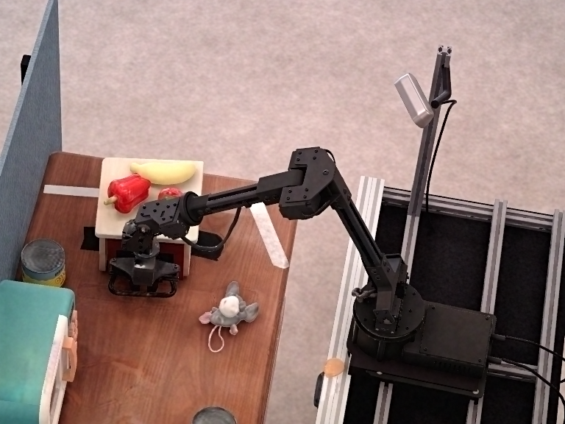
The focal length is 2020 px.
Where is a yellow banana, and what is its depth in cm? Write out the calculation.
Position in the image: (175, 171)
Edges: (162, 163), (163, 184)
Apparent size = sqrt((163 - 162)**2 + (184 - 163)**2) = 21 px
True size ~ 3.1 cm
Distance from the camera = focal length * true size / apparent size = 2020 * 3.1 / 21 = 298.2 cm
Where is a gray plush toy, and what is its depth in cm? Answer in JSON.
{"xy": [230, 309], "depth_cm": 294.9}
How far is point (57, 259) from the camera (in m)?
2.97
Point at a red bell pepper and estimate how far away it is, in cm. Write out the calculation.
Position in the image: (119, 195)
Edges: (118, 211), (137, 173)
Apparent size = sqrt((137 - 118)**2 + (211 - 173)**2) = 42 px
True size ~ 6.4 cm
Distance from the camera = focal length * true size / apparent size = 2020 * 6.4 / 42 = 307.8 cm
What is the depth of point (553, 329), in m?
3.00
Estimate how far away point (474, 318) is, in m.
2.93
